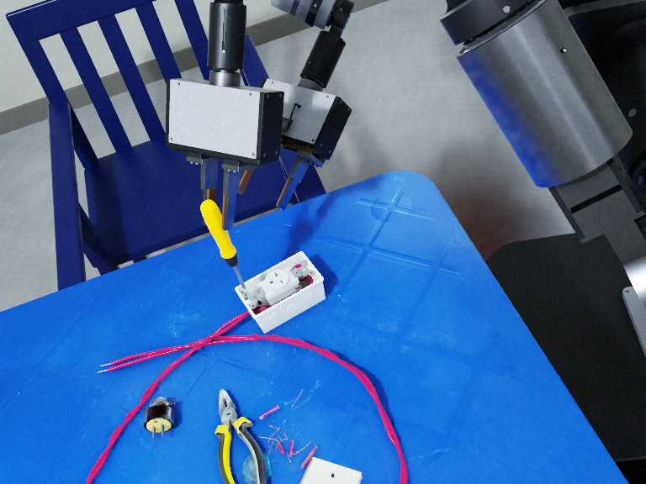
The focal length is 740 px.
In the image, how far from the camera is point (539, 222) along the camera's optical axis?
207.3cm

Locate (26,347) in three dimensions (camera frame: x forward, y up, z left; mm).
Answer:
(1115, -160, 448)

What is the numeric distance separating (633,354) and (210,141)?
3.053 feet

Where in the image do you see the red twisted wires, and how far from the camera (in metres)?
(367, 381), 0.926 metres

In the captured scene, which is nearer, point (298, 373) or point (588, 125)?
point (588, 125)

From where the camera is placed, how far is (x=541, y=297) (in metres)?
1.51

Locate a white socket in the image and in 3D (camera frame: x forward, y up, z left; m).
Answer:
(276, 287), at (1.022, -0.064, 0.065)

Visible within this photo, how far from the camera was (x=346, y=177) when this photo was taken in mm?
2361

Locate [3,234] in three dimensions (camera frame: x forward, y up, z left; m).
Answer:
(2.513, 0.024, 1.088)

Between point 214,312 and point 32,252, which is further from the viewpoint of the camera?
point 32,252

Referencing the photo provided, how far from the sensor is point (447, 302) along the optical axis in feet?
3.33

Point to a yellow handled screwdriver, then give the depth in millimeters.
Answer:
(210, 208), 898 millimeters

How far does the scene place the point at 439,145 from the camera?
2.38m

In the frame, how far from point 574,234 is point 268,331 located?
2.778 feet

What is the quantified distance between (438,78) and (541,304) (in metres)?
1.33

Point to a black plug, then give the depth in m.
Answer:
[155, 423], 0.947 m

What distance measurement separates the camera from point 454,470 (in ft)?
2.79

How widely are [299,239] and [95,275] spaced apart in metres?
1.32

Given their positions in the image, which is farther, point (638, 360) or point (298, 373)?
point (638, 360)

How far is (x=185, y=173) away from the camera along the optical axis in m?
1.84

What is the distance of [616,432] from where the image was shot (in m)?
1.28
